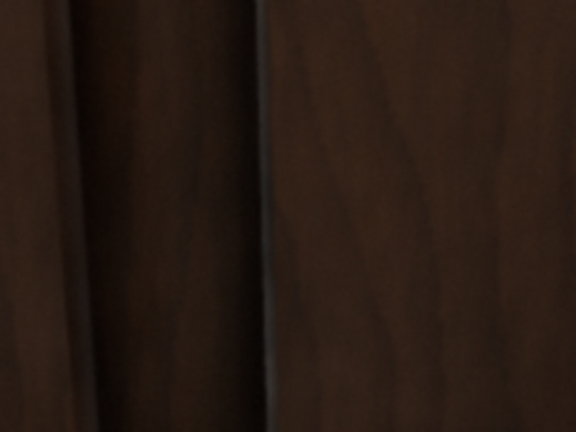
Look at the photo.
Is the surface at (445, 146) more than 3 in from where the picture was taken? (Y/N)
Y
Quick one: depth of the surface at (145, 280)? [inches]
around 4.9 in
What distance separates the surface at (175, 88) from the camera? [inches]
around 4.7 in
